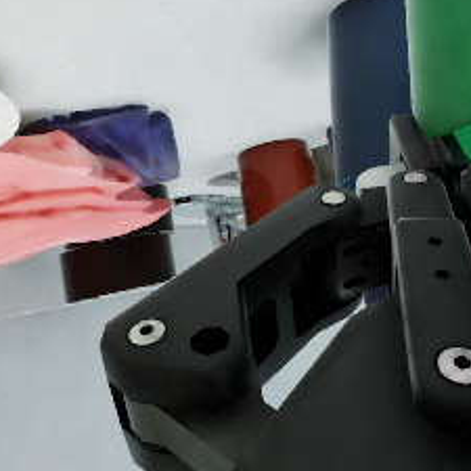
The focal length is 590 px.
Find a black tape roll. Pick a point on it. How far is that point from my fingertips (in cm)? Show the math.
Where the fingertips would meet: at (414, 143), depth ≈ 17.1 cm
Black tape roll: at (149, 256), depth ≈ 57.9 cm
Forward = object depth − fingertip depth = 57.9 − 17.1 = 40.8 cm
Right of the fingertips ≈ -17.4 cm
Down from the fingertips ≈ 9.2 cm
Total distance = √(forward² + right² + down²) = √(40.8² + (-17.4)² + 9.2²) = 45.3 cm
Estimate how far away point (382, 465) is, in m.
0.07
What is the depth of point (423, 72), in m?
0.15
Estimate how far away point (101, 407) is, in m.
0.75
